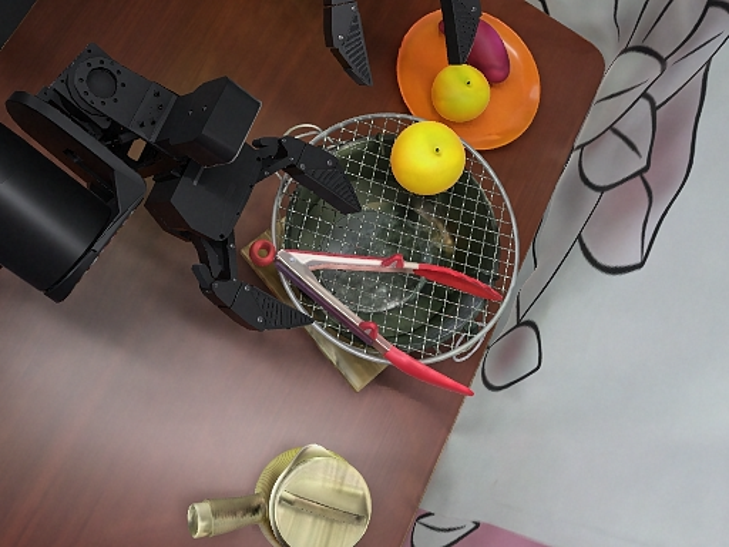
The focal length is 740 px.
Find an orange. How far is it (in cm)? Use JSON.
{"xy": [437, 163], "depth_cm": 70.4}
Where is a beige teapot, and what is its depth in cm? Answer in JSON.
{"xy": [248, 510], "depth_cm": 74.0}
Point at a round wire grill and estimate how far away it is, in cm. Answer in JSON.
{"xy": [494, 178], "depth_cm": 77.8}
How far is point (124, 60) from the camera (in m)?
0.893
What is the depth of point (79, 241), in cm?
48.9
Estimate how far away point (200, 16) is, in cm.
92.6
